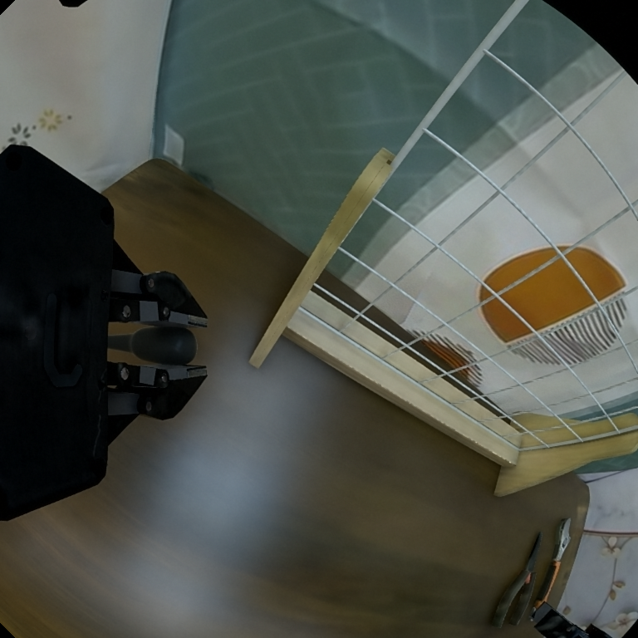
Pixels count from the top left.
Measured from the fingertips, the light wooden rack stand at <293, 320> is 0.129 m away.
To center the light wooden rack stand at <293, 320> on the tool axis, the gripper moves 0.039 m right and 0.026 m up.
